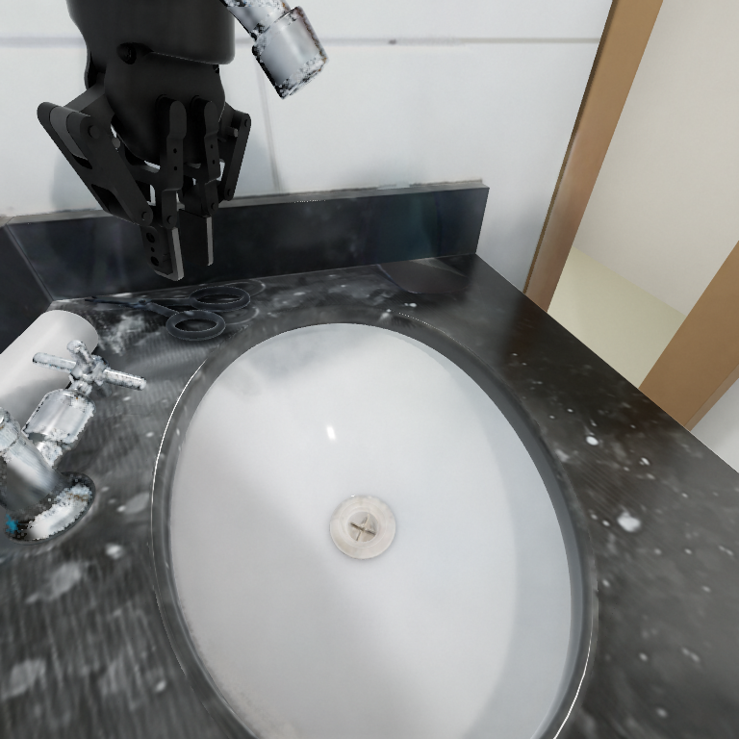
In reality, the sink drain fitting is 57 mm wide.
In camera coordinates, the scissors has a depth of 312 mm.
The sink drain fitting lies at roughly 369 mm from the camera.
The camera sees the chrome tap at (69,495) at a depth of 196 mm.
